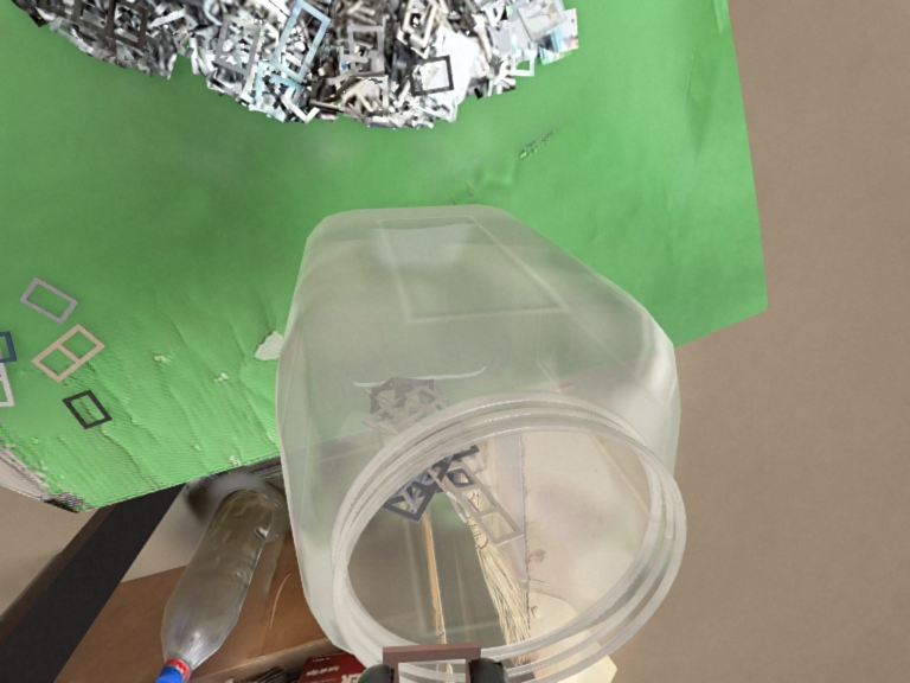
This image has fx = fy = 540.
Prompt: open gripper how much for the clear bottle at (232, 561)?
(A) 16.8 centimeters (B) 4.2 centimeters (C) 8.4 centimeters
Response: C

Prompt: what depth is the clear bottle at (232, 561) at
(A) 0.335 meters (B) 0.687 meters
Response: B

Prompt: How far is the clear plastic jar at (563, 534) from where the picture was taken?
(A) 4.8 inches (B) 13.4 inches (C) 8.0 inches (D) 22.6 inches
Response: C

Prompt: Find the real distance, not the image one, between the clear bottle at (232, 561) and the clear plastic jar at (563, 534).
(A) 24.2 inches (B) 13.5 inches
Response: A

